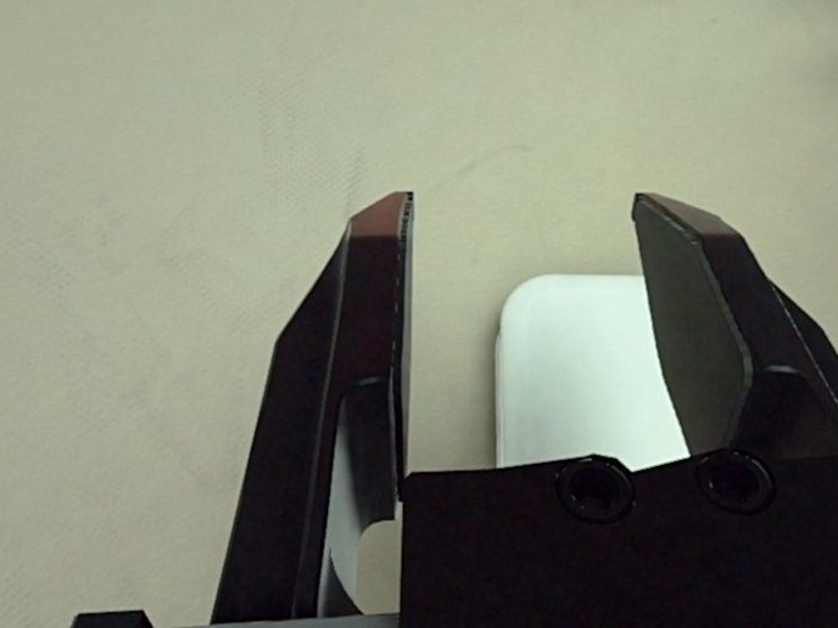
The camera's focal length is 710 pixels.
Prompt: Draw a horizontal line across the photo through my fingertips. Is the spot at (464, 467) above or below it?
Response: In the photo, the spot at (464, 467) is below the fingertips.

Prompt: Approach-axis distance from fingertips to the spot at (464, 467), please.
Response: About 2.4 cm, forward only.

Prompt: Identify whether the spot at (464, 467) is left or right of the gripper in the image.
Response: I'd say left.

